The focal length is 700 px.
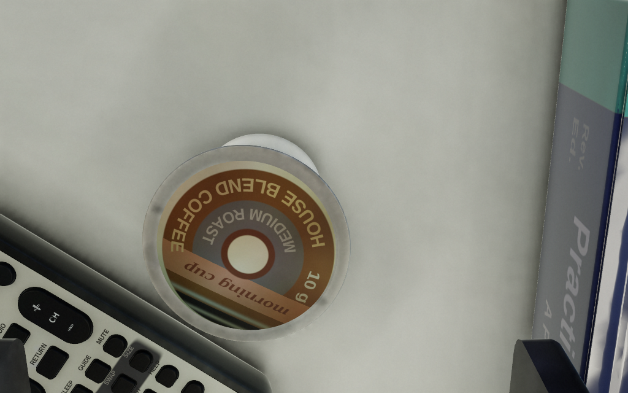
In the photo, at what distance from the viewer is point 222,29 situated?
0.190 metres

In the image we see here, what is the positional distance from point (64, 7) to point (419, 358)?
14.8cm

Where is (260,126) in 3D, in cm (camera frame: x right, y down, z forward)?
(-1.5, -2.0, 19.9)

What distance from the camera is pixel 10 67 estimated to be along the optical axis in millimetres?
194

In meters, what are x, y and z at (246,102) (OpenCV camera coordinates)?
(-0.019, -0.026, 0.197)

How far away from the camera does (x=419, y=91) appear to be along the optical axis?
0.195 meters

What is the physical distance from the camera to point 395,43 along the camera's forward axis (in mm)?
191

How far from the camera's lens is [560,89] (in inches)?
7.53

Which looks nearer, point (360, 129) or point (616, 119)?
point (616, 119)

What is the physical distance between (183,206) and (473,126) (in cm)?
8.8

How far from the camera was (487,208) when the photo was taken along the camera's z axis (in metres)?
0.207

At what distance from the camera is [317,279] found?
163 millimetres

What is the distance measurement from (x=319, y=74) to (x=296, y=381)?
3.91 inches

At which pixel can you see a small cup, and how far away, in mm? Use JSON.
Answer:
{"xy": [237, 211], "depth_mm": 157}

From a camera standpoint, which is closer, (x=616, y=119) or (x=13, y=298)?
(x=616, y=119)

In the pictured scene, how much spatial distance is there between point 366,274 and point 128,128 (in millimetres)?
83

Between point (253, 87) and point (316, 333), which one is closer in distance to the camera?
point (253, 87)

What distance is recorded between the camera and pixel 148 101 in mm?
197
